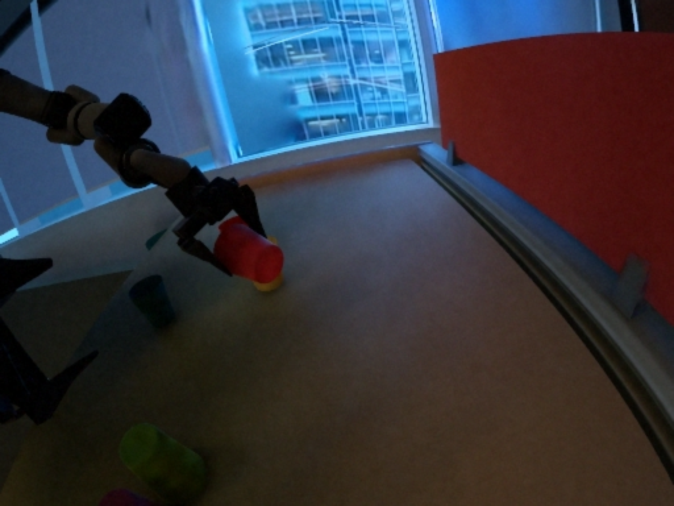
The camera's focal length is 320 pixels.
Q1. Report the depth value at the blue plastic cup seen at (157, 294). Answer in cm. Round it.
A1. About 51 centimeters.

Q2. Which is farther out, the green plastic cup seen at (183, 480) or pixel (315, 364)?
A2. Pixel (315, 364).

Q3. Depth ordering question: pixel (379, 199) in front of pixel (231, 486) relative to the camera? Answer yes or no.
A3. No.

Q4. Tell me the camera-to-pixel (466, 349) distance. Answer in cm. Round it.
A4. About 38 centimeters.

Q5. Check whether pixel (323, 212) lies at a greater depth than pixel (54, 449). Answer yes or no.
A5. Yes.

